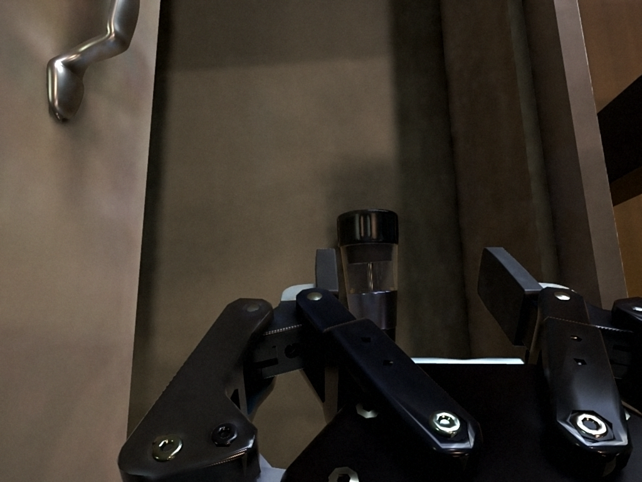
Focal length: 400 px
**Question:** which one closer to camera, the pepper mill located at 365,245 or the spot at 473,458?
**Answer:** the spot at 473,458

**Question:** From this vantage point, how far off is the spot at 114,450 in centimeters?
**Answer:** approx. 17.3 cm

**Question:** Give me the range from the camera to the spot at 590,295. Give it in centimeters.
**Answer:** approx. 20.4 cm

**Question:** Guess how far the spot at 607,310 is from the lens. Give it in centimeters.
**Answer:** approx. 12.0 cm

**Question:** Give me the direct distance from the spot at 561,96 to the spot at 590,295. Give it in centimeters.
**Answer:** approx. 11.2 cm

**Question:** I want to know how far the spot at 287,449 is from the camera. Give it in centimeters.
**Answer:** approx. 38.8 cm

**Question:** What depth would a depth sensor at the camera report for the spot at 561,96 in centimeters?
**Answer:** approx. 22.6 cm

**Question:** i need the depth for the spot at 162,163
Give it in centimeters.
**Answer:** approx. 46.3 cm

